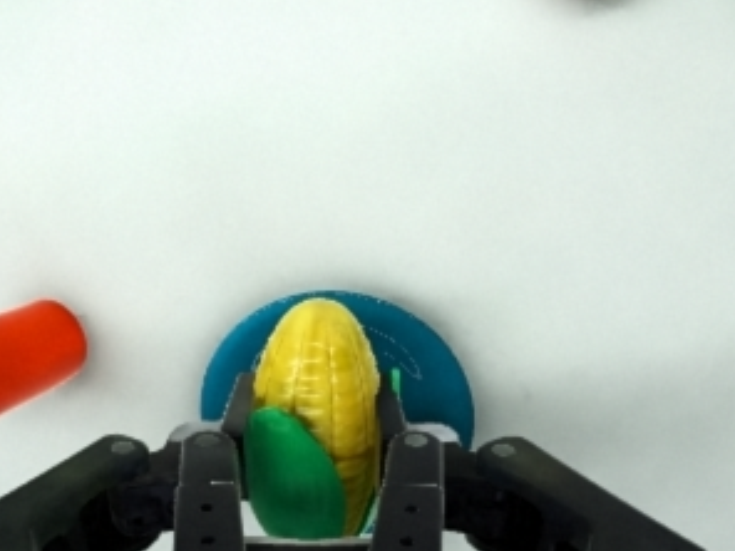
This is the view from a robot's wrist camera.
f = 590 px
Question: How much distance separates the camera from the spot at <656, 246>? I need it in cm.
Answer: 19.8 cm.

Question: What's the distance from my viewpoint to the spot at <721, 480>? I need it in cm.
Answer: 21.9 cm.

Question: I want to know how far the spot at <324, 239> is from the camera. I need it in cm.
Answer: 20.6 cm.

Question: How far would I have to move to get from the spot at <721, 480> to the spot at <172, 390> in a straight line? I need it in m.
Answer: 0.235 m.

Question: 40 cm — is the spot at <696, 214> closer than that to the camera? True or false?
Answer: True.

